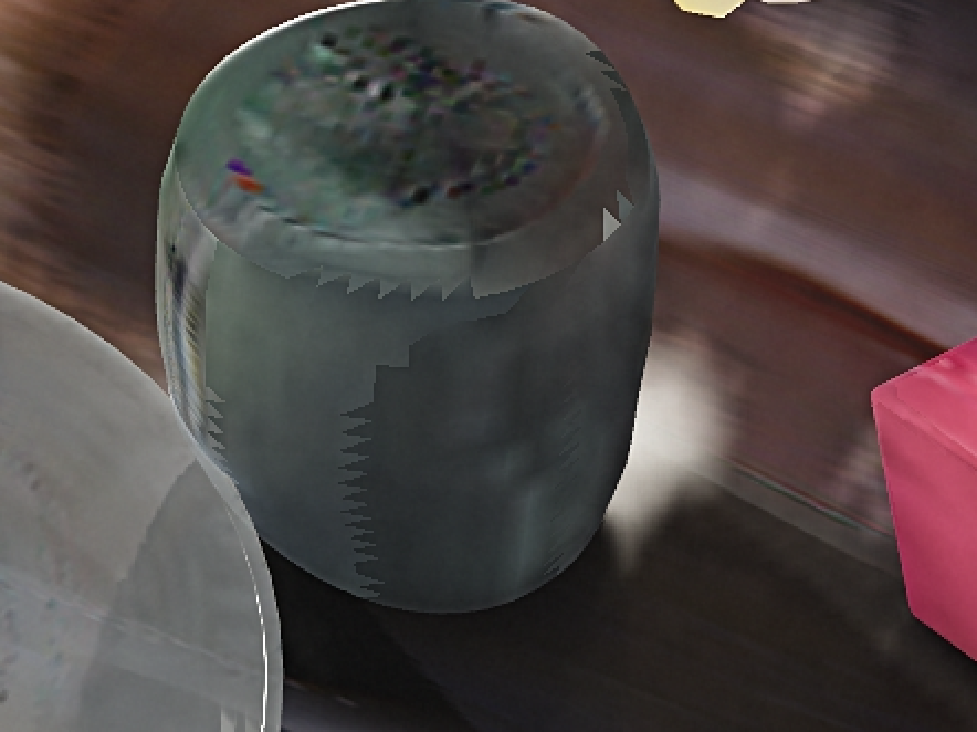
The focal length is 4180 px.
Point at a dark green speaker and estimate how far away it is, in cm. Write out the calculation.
Pixel: (403, 299)
Edges: (157, 292), (653, 312)
Span in pixels = √((653 - 157)² + (312 - 292)²) = 496 px
Physical span ≈ 9.5 cm
Distance from the camera = focal length · physical span / span in pixels = 4180 · 9.5 / 496 = 80.1 cm
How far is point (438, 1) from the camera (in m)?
0.807
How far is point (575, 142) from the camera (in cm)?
78.5
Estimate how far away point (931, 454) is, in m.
0.807
